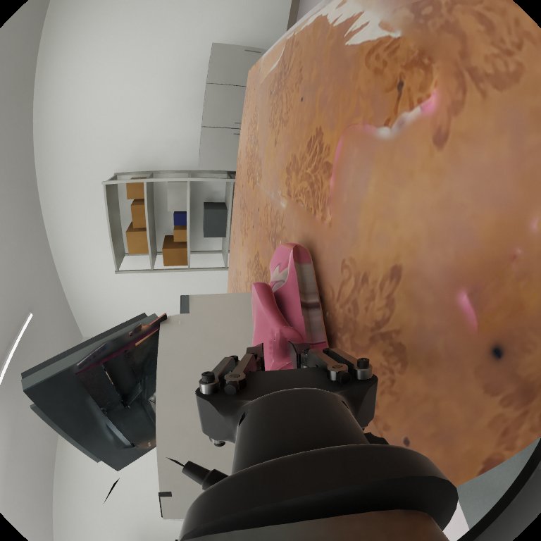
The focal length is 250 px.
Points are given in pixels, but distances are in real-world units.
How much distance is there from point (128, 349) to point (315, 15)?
565 millimetres

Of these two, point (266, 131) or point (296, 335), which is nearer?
point (296, 335)

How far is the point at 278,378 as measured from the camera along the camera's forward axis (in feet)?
0.408

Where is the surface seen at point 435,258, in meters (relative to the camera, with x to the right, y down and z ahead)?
(0.096, -0.007, 0.124)

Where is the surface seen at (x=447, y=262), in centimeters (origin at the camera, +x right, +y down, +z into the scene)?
(9.9, -0.5, 11.6)

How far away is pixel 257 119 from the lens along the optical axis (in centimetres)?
49.6

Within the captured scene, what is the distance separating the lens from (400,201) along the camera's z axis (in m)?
0.149

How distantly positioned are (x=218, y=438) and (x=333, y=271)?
18.2 centimetres

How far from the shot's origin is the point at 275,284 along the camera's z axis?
0.946 ft

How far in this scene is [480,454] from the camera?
0.075m

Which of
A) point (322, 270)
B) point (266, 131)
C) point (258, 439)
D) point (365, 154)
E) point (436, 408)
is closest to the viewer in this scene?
point (258, 439)

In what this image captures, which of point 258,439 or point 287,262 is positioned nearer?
point 258,439

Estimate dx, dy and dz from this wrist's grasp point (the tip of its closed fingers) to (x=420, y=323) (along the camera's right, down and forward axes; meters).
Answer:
(0.089, -0.037, -0.092)

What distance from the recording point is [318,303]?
253mm

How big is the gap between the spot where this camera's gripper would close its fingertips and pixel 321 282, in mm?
83

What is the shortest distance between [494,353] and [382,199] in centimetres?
12.7

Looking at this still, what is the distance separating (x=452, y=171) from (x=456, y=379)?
116mm

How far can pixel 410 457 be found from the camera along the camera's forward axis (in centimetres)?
3.5

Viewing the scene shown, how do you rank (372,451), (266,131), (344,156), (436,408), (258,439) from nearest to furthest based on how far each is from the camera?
(372,451) < (258,439) < (436,408) < (344,156) < (266,131)

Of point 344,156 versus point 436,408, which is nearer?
point 436,408

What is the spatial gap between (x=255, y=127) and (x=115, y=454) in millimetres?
847

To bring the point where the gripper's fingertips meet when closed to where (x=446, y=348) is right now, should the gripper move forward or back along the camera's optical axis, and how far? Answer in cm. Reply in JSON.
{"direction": "back", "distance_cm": 11.4}

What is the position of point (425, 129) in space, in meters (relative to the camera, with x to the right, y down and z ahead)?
(0.096, -0.087, 0.117)

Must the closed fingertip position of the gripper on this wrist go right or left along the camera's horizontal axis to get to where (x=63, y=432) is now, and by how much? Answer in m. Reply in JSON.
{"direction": "left", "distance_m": 0.398}

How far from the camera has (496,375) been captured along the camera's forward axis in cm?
8.0

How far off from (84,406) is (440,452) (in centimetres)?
48.5

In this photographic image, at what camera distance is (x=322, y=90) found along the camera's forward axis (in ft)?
0.740
